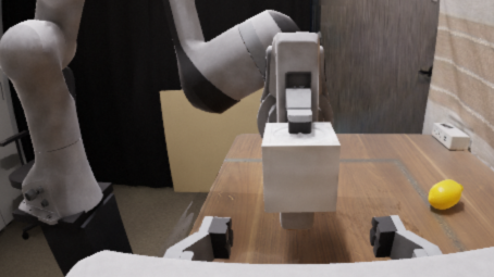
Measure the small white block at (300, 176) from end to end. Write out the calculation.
Physical span: about 5.8 cm
Edge pixels: (300, 132), (300, 211)
Span in the image = 211 - 132 = 79 px
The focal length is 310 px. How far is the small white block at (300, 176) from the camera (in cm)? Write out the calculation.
Depth = focal length * physical span / span in the image = 310 * 5.8 / 79 = 22.8 cm
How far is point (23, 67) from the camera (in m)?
0.35
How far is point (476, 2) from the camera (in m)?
0.73
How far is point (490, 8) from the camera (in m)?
0.67
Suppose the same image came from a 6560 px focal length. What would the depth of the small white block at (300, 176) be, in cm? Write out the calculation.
Depth = focal length * physical span / span in the image = 6560 * 5.8 / 79 = 481.6 cm
